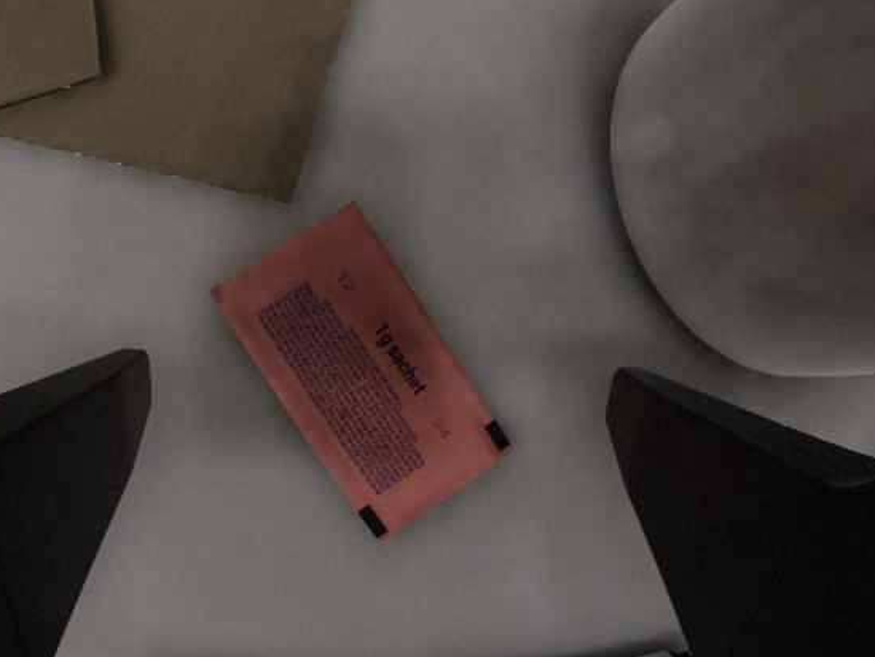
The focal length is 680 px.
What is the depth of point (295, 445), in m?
0.136
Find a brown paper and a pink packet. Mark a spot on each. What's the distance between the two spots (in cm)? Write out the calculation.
Brown paper: at (254, 11), depth ≈ 15.0 cm
Pink packet: at (396, 415), depth ≈ 13.4 cm
Gap in the image plane ≈ 9.3 cm
Depth gap = 15.0 − 13.4 = 1.6 cm
Total distance = √(gap in the image plane² + depth gap²) = √(9.3² + 1.6²) = 9.4 cm
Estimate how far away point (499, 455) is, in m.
0.133
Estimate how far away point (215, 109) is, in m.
0.146
